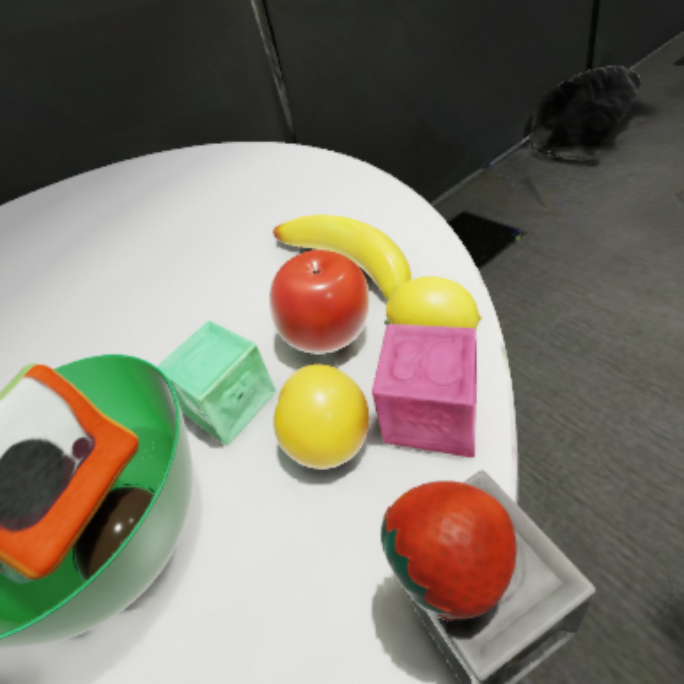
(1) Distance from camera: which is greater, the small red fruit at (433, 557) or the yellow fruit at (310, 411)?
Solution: the yellow fruit
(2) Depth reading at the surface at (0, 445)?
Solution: 20.4 cm
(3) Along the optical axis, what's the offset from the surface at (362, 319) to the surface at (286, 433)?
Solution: -6.1 cm
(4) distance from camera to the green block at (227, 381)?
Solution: 30.6 cm
